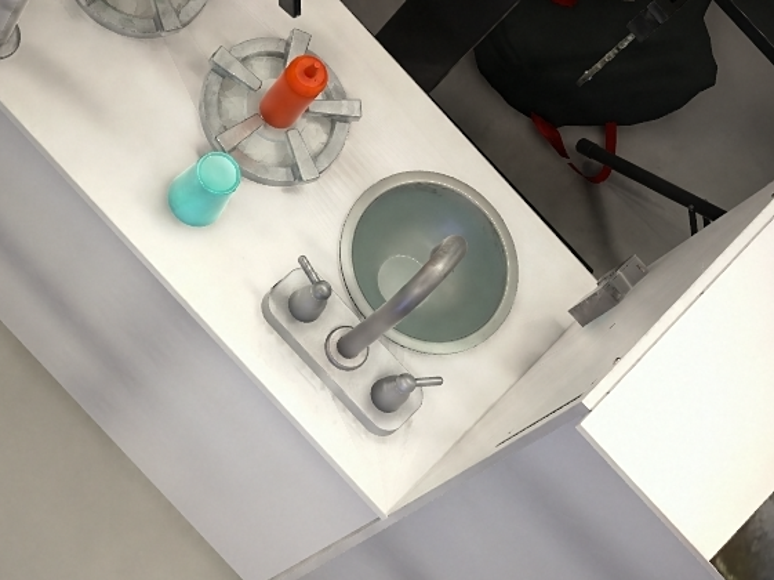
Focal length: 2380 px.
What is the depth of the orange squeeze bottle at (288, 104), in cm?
202.3
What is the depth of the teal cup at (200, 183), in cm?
193.9
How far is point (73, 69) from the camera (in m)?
1.980
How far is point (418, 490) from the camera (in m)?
1.943
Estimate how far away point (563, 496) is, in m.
1.763
